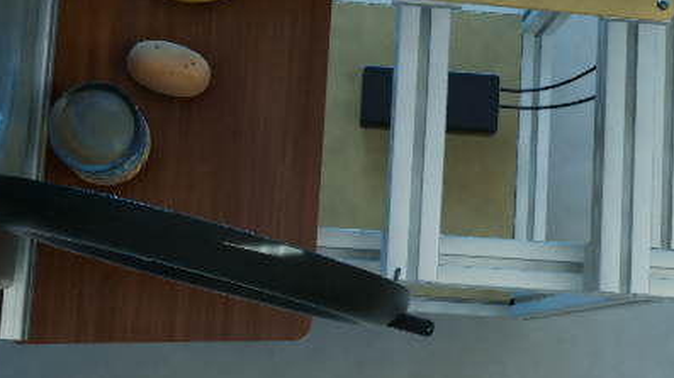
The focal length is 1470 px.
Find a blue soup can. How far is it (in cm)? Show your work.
Position in the image: (111, 133)
Opposite edges: (68, 165), (132, 100)
Apparent size = sqrt((132 - 68)^2 + (165 - 100)^2) = 91 px
Actual size: about 6.1 cm
Distance from the camera = focal length * actual size / apparent size = 1470 * 6.1 / 91 = 98.5 cm
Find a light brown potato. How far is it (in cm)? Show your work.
Position in the image: (167, 60)
Opposite edges: (129, 57), (208, 80)
Apparent size = sqrt((208 - 129)^2 + (80 - 57)^2) = 82 px
Actual size: about 5.9 cm
Distance from the camera = focal length * actual size / apparent size = 1470 * 5.9 / 82 = 105.8 cm
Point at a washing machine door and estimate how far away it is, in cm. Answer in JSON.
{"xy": [213, 268], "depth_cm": 74.0}
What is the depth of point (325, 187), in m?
1.698
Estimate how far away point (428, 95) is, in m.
1.070
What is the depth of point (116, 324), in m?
1.062
